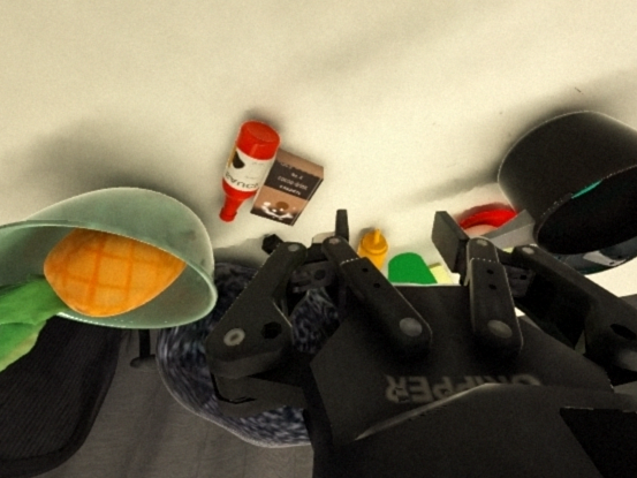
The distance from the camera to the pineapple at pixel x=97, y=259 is 8.2 inches.
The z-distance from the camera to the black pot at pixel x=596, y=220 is 9.0 inches.
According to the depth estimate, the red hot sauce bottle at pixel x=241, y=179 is 8.9 inches from the camera.
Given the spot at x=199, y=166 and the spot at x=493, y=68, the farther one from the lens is the spot at x=199, y=166.
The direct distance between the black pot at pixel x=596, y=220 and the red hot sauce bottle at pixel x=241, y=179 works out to 13.5 inches.
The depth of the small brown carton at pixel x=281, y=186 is 9.7 inches.
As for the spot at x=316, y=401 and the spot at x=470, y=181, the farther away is the spot at x=470, y=181.
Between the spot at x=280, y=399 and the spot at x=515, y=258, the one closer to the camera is the spot at x=280, y=399.
